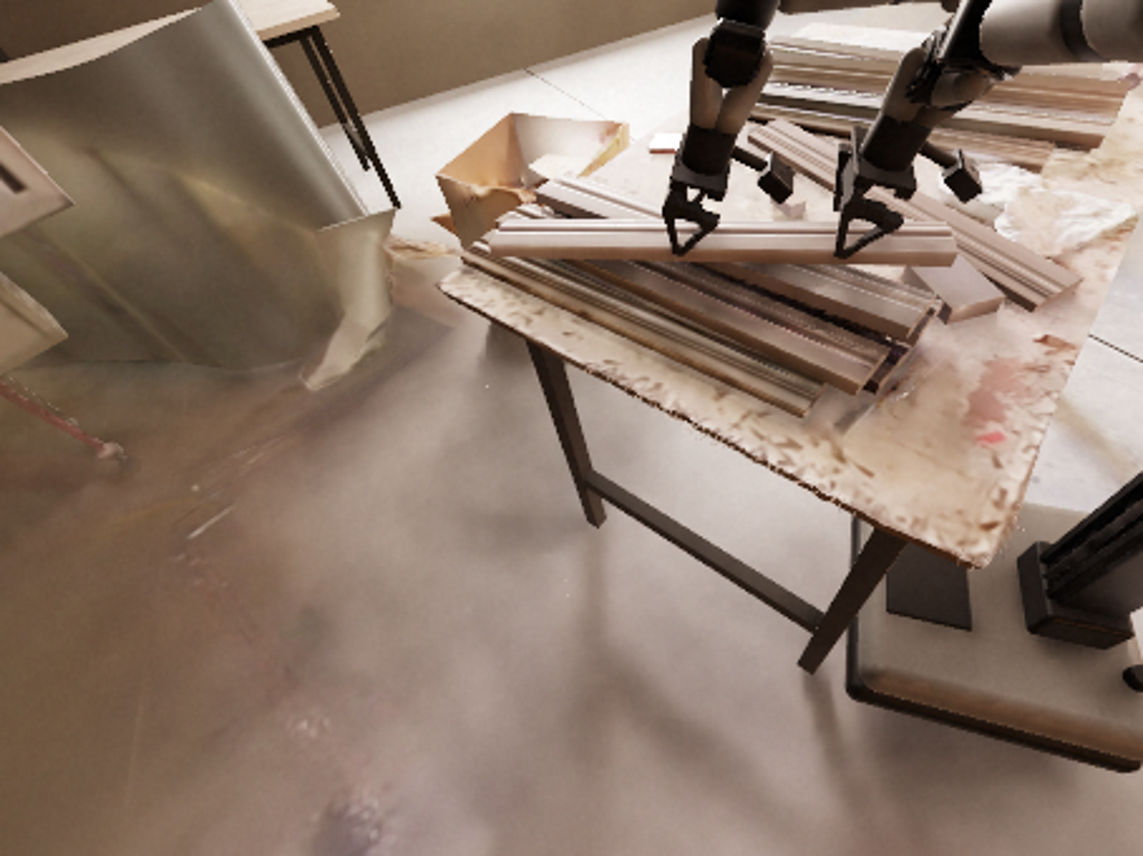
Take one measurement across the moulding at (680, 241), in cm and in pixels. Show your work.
Physical size ≈ 58.8 cm
Edge pixels: (490, 240), (956, 244)
Apparent size = √((956 − 490)² + (244 − 240)²) = 466 px
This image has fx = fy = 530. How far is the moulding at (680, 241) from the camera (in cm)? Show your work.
Depth = focal length × physical size ÷ apparent size = 530 × 58.8 ÷ 466 = 66.9 cm
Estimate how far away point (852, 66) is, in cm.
99.8
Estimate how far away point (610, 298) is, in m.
0.735
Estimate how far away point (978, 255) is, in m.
0.698
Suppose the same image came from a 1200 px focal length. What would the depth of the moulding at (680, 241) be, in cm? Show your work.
Depth = focal length × physical size ÷ apparent size = 1200 × 58.8 ÷ 466 = 151.4 cm
